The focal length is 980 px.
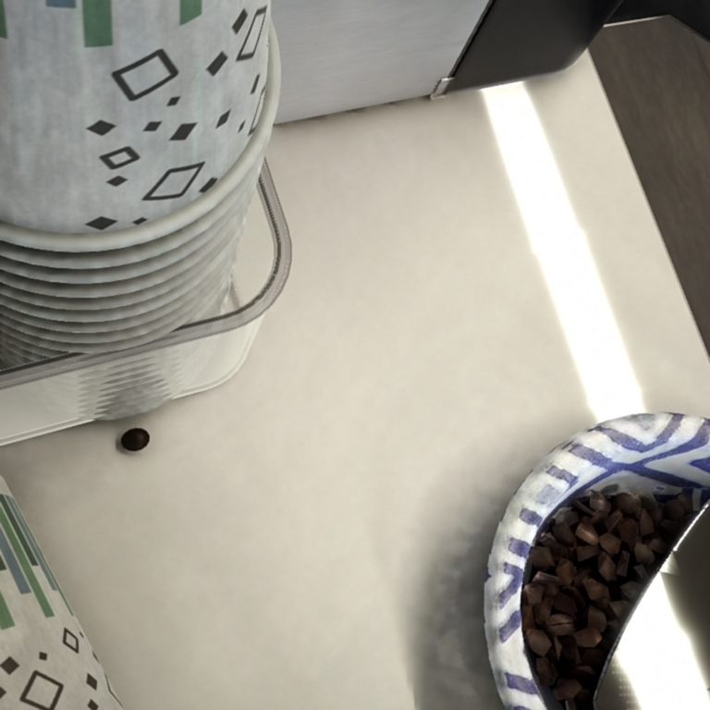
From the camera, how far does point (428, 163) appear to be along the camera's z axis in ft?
1.387

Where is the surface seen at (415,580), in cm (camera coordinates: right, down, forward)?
(2.3, 8.6, 37.5)

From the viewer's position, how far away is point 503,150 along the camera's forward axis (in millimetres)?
432

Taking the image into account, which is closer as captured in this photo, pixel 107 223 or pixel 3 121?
pixel 3 121

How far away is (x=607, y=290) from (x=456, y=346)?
0.075 metres

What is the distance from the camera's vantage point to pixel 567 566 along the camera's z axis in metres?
0.372

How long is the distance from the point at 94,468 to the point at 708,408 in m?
0.253

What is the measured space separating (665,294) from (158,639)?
0.254 metres

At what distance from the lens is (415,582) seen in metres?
0.374

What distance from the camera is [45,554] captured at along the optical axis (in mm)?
350

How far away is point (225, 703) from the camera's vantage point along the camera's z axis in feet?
1.146

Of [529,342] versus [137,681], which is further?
[529,342]

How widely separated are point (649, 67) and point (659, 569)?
1.316 m

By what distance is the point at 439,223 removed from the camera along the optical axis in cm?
41.6

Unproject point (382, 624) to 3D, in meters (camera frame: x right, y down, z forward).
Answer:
(0.010, 0.101, 0.368)

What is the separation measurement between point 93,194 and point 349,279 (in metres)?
0.217

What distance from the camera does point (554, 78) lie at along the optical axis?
0.447 m

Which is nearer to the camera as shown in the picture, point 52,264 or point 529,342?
point 52,264

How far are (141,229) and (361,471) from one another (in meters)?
0.195

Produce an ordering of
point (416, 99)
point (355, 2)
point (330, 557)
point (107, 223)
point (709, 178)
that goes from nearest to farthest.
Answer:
point (107, 223), point (355, 2), point (330, 557), point (416, 99), point (709, 178)

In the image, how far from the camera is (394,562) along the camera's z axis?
0.375m

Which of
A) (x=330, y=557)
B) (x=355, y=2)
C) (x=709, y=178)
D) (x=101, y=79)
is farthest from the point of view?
(x=709, y=178)

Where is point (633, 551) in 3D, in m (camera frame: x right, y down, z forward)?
(0.107, 0.075, 0.376)
